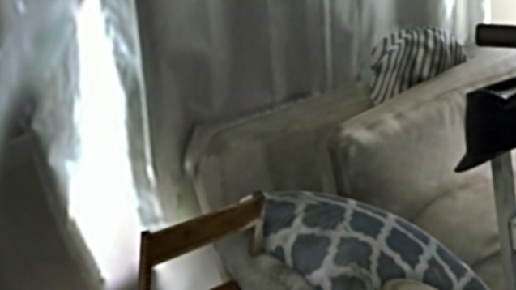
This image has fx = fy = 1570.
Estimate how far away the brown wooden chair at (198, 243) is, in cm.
290.2
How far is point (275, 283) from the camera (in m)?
2.871
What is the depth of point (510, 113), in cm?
269.6
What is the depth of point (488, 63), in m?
3.341
